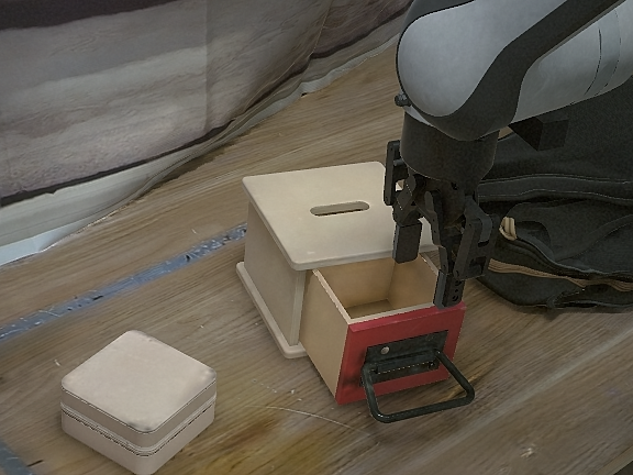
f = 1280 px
The pale square box near (x=131, y=412) appears at a camera distance of 103.7 centimetres.
In the comparison between the spot at pixel (x=190, y=8) and the spot at pixel (x=452, y=416), the closer to the camera is the spot at pixel (x=452, y=416).
In the real scene, the pale square box near (x=131, y=412) and the pale wooden box near (x=324, y=211) are separated by 29.3 centimetres, point to point.
Seen from the camera, the pale wooden box near (x=324, y=211) lies at a depth of 121.9 centimetres.
Along the camera's viewing axis, the spot at pixel (x=376, y=356) is 111.8 centimetres out.
